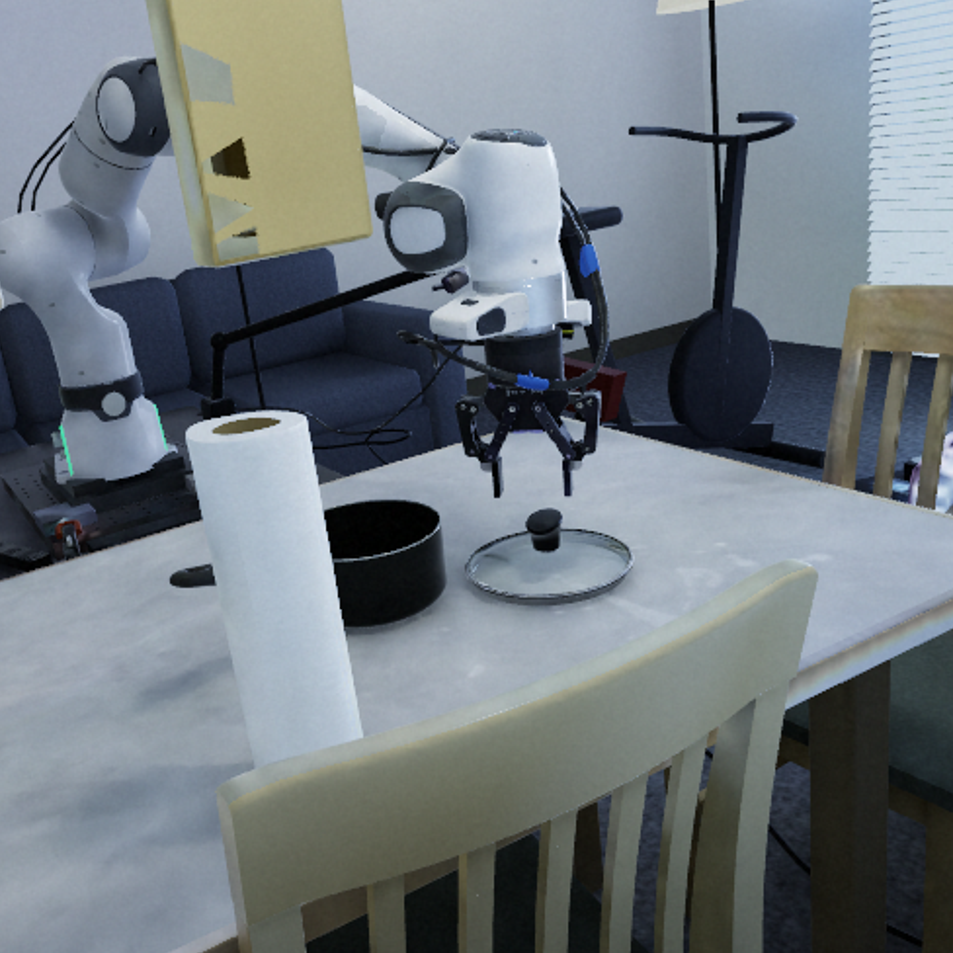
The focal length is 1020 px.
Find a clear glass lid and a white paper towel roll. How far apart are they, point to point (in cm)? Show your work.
Clear glass lid: at (547, 567), depth ≈ 101.1 cm
White paper towel roll: at (272, 483), depth ≈ 66.2 cm
Gap in the image plane ≈ 26.8 cm
Depth gap = 101.1 - 66.2 = 34.9 cm
Straight-line distance = √(gap in the image plane² + depth gap²) = √(26.8² + 34.9²) = 44.0 cm
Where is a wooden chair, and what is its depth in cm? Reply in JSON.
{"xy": [436, 799], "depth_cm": 57.0}
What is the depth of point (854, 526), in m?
1.05
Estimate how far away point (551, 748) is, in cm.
58.7
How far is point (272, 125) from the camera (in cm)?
38.9
